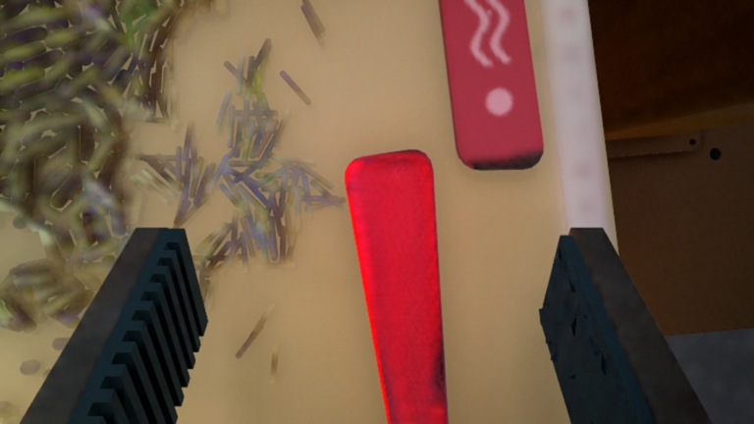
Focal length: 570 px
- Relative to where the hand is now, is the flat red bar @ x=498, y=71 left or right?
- right
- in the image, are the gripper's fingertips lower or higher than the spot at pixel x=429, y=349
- higher
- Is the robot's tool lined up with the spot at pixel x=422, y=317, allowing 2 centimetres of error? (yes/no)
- no
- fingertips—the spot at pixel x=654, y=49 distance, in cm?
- around 32.2 centimetres
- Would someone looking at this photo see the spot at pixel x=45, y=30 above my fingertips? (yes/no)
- yes
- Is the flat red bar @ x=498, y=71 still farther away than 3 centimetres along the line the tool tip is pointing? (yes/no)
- yes
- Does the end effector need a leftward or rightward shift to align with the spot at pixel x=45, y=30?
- left
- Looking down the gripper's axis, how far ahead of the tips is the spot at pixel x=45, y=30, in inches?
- around 2.4 inches
